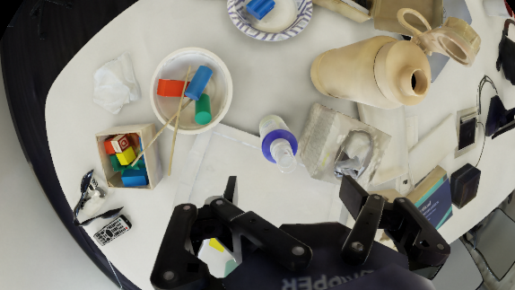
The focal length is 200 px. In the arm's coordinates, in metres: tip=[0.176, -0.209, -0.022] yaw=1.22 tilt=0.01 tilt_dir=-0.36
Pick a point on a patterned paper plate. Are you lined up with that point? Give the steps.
Patterned paper plate: at (290, 14)
Spot straight below the gripper: (280, 155)
Offset right in the picture ≈ 0.037 m
Offset up in the picture ≈ 0.222 m
Picture right, in the arm's axes = (cos(yaw), sin(yaw)) = (cos(1.22), sin(1.22)) = (0.344, 0.939)
Picture up, in the arm's axes = (-sin(yaw), cos(yaw)) = (-0.939, 0.344)
Move = offset right × picture right + offset up × picture up = 0.037 × (0.344, 0.939) + 0.222 × (-0.939, 0.344) = (-0.196, 0.111) m
New position = tip + move = (0.176, -0.209) + (-0.196, 0.111) = (-0.020, -0.098) m
Distance to move = √((-0.196)² + 0.111²) = 0.225 m
Lined up (within 0.02 m)? 0.225 ≥ 0.02, so no
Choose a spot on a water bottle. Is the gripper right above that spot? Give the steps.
Water bottle: at (336, 67)
Spot straight below the gripper: (280, 155)
Offset right in the picture ≈ 0.081 m
Offset up in the picture ≈ 0.106 m
Picture right, in the arm's axes = (cos(yaw), sin(yaw)) = (cos(1.22), sin(1.22)) = (0.344, 0.939)
Picture up, in the arm's axes = (-sin(yaw), cos(yaw)) = (-0.939, 0.344)
Move = offset right × picture right + offset up × picture up = 0.081 × (0.344, 0.939) + 0.106 × (-0.939, 0.344) = (-0.072, 0.113) m
New position = tip + move = (0.176, -0.209) + (-0.072, 0.113) = (0.104, -0.096) m
Distance to move = √((-0.072)² + 0.113²) = 0.134 m
Lined up (within 0.02 m)? 0.134 ≥ 0.02, so no
